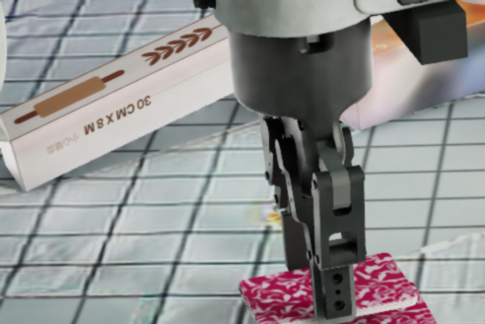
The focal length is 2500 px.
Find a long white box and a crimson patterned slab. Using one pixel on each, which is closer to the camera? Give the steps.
Long white box: pixel (98, 129), depth ≈ 156.6 cm
Crimson patterned slab: pixel (288, 311), depth ≈ 135.6 cm
Comparison: 135.6 < 156.6
Closer: crimson patterned slab
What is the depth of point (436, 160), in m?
1.560
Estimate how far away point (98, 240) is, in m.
1.500
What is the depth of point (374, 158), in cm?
157.0
